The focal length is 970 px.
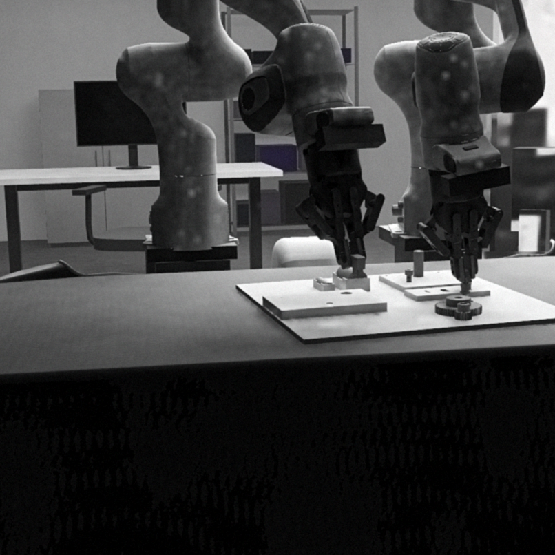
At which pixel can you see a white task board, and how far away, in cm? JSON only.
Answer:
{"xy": [287, 304], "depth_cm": 132.6}

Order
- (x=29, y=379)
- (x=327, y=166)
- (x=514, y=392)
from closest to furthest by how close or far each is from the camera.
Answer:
(x=29, y=379) < (x=514, y=392) < (x=327, y=166)

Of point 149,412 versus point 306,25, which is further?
point 306,25

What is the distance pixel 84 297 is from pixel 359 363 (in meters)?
0.55

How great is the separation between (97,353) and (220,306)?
0.958ft

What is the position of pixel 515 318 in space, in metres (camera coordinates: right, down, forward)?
(0.312, 0.054, 1.271)

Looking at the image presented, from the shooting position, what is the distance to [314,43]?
1.32 meters

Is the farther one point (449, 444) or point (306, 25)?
point (306, 25)

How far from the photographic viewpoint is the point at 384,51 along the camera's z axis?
1877mm

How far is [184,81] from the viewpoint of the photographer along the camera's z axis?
1.79 m

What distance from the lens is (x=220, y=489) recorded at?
1124 mm

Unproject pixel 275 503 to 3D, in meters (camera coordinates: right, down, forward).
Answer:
(-0.002, 0.263, 1.132)

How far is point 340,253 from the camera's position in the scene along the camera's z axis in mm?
1306

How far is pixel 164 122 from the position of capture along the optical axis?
5.911ft

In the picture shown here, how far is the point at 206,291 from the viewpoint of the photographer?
1.53m

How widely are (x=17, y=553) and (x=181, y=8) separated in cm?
100.0

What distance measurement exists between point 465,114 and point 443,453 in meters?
0.46

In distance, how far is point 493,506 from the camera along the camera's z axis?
3.858ft
